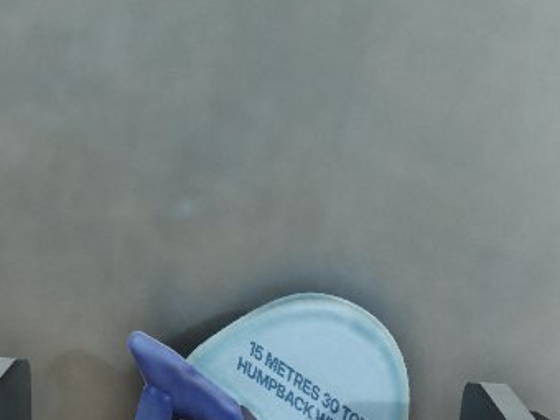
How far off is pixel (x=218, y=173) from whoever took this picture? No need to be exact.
15 cm
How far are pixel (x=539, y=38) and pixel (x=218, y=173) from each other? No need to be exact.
7 cm
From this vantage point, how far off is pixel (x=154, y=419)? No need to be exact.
15 cm
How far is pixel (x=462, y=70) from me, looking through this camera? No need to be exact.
15 cm
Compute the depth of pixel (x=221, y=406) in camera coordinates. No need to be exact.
15 cm
